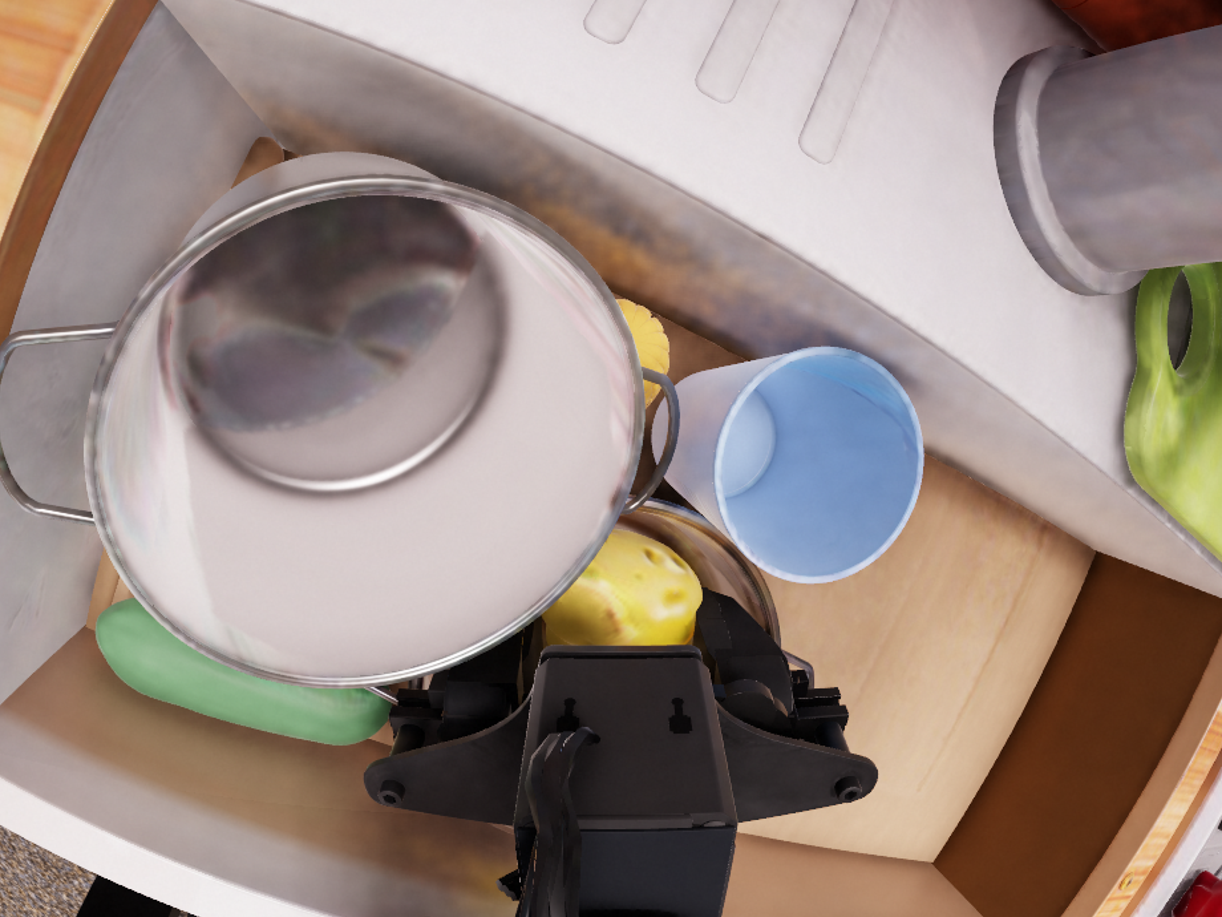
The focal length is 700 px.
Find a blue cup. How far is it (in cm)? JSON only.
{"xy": [784, 429], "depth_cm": 19.1}
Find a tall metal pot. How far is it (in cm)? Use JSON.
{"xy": [373, 440], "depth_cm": 17.2}
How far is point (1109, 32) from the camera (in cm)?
9.6
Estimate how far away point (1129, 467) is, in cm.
12.1
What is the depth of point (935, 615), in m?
0.221
